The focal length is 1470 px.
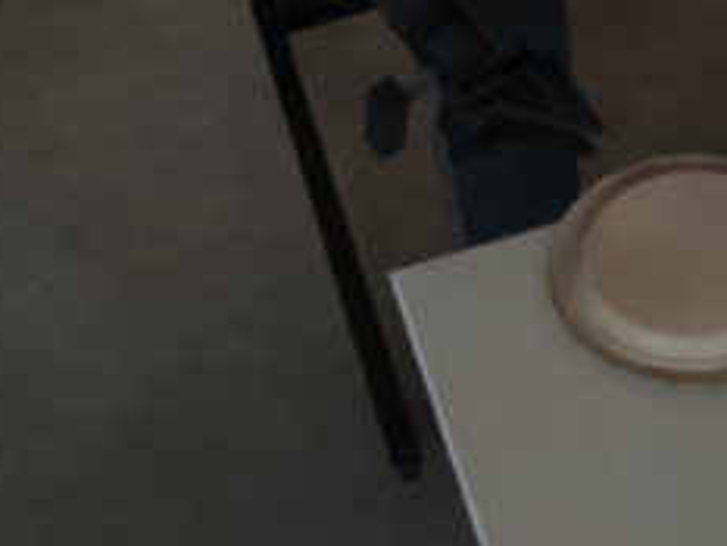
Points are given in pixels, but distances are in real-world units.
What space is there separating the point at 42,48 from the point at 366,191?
700mm

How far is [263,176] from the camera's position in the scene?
2.341m

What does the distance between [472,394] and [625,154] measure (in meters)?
1.200

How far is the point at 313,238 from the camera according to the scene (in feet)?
7.359

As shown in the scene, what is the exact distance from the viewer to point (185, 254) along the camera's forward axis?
226.7cm

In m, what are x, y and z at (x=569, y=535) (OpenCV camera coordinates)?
(0.146, 0.186, 1.030)

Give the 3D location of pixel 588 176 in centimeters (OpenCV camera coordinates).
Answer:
(34.2, -14.7, 222.8)

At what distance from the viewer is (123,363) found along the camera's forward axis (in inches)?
84.91

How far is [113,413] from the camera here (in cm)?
210.4

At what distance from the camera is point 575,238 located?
3.894 feet

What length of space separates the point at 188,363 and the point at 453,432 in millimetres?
1083

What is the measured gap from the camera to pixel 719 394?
1080 millimetres

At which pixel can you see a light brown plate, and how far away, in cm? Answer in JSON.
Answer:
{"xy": [659, 251], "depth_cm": 114.6}

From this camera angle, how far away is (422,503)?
1.925m

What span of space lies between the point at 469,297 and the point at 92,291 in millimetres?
1182
